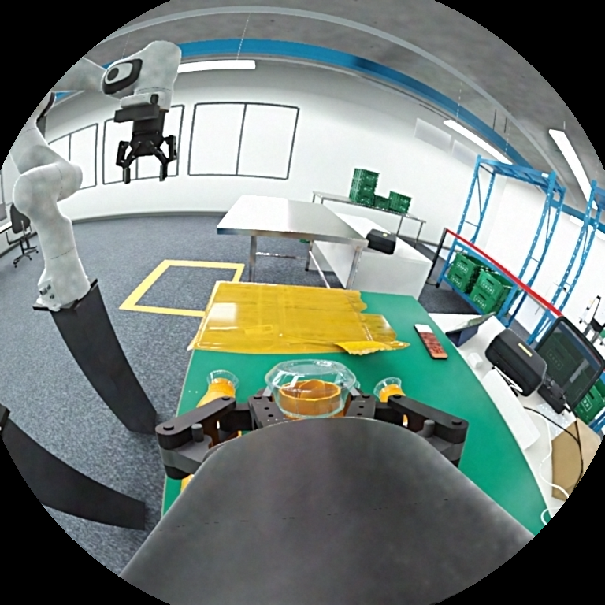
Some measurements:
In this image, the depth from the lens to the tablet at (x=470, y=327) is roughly twenty-four inches.
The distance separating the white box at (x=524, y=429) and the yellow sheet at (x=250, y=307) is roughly thirty-five inches.
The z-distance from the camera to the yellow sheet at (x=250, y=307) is twenty-six inches.
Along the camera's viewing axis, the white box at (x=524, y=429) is thirteen inches out.
